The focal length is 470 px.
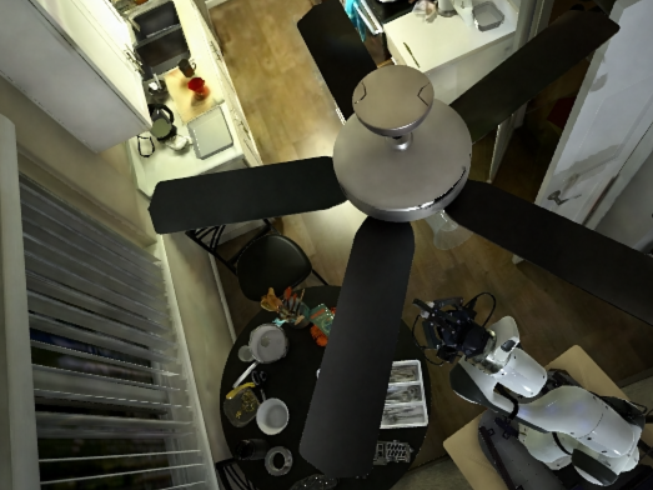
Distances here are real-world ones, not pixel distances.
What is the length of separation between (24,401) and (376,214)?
3.462 ft

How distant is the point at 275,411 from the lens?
2.342 meters

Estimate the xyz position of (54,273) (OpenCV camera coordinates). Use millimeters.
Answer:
(-1034, 106, 1785)

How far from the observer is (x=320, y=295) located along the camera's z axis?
8.270ft

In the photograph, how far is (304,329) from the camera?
97.29 inches

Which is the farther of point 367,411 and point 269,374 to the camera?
point 269,374

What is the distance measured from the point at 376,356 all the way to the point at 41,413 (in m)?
1.082

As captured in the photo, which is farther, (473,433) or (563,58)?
(473,433)

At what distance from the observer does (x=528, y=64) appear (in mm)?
1140

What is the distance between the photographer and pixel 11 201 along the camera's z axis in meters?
1.527

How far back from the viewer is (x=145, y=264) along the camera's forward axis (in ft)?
8.256

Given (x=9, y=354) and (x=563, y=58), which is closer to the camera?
(x=563, y=58)

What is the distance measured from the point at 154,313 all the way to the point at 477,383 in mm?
1784

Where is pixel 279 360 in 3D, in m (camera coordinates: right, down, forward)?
(-0.241, 0.586, 2.410)

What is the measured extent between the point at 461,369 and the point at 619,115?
132.2 centimetres

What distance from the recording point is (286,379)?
2.394 m

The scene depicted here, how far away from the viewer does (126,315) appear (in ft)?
6.990
